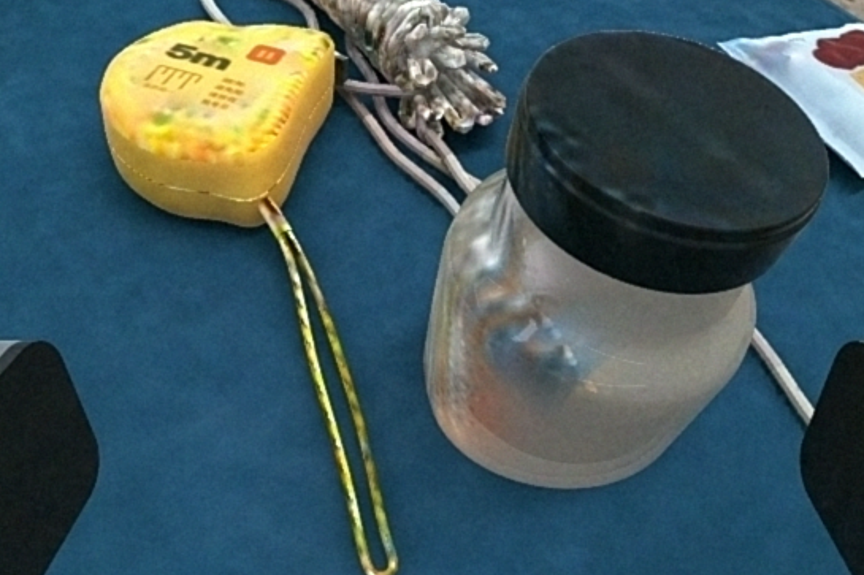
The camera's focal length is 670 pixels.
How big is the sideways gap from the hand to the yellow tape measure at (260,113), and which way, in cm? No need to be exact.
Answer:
Left: 6 centimetres
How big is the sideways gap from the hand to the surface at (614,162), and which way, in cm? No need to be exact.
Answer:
Right: 3 centimetres
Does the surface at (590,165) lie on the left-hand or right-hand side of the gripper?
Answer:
Right
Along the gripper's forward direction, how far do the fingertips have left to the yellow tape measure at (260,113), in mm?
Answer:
144 millimetres
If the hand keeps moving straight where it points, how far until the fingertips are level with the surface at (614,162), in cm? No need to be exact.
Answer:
5 centimetres
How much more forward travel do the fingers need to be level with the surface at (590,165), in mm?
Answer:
52 millimetres
